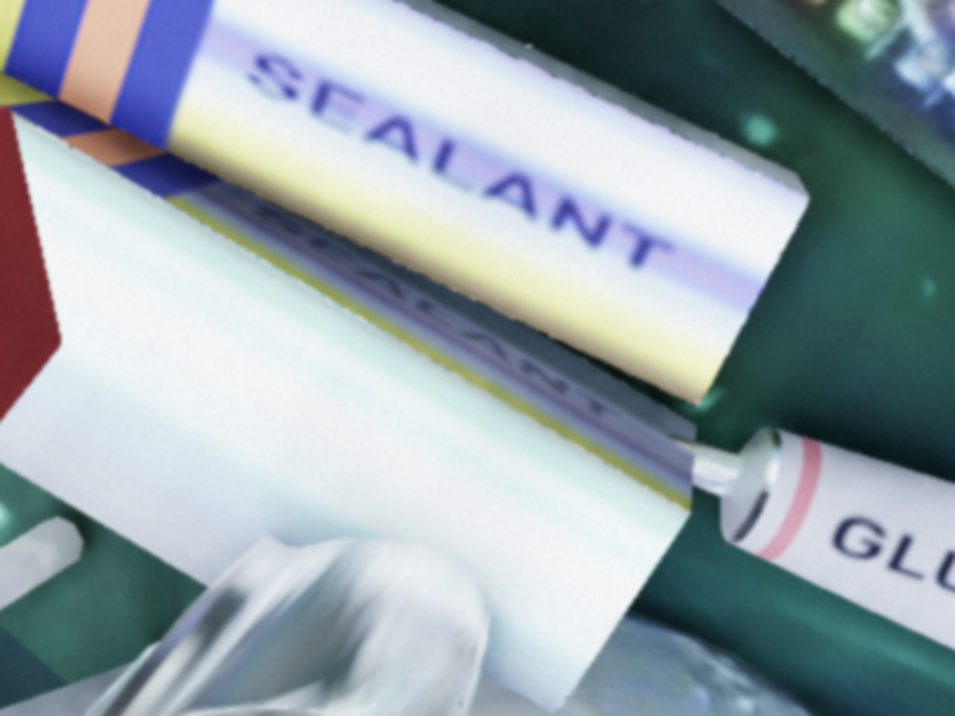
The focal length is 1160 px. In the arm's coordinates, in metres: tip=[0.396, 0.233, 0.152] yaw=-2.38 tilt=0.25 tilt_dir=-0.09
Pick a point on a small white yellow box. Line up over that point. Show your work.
Small white yellow box: pixel (564, 170)
Going straight down, the gripper lands at: (661, 71)
Offset right in the picture ≈ -0.021 m
Offset up in the picture ≈ -0.022 m
Picture right, in the arm's axes = (cos(yaw), sin(yaw)) = (cos(-2.38), sin(-2.38)) = (-0.724, -0.690)
Picture up, in the arm's axes = (-sin(yaw), cos(yaw)) = (0.690, -0.724)
Move = offset right × picture right + offset up × picture up = -0.021 × (-0.724, -0.690) + (-0.022) × (0.690, -0.724) = (0.000, 0.030) m
Goal = tip + move = (0.396, 0.233) + (0.000, 0.030) = (0.396, 0.263) m
Distance to move = √(0.000² + 0.030²) = 0.030 m
Lined up to begin with (within 0.02 m)? 0.030 ≥ 0.02, so no
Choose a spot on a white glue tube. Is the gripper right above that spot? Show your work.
White glue tube: pixel (838, 522)
Going straight down, the gripper lands at: (661, 71)
Offset right in the picture ≈ 0.047 m
Offset up in the picture ≈ -0.114 m
Picture right, in the arm's axes = (cos(yaw), sin(yaw)) = (cos(-2.38), sin(-2.38)) = (-0.724, -0.690)
Picture up, in the arm's axes = (-sin(yaw), cos(yaw)) = (0.690, -0.724)
Move = offset right × picture right + offset up × picture up = 0.047 × (-0.724, -0.690) + (-0.114) × (0.690, -0.724) = (-0.113, 0.050) m
Goal = tip + move = (0.396, 0.233) + (-0.113, 0.050) = (0.283, 0.283) m
Distance to move = √((-0.113)² + 0.050²) = 0.124 m
Lined up (within 0.02 m)? 0.124 ≥ 0.02, so no
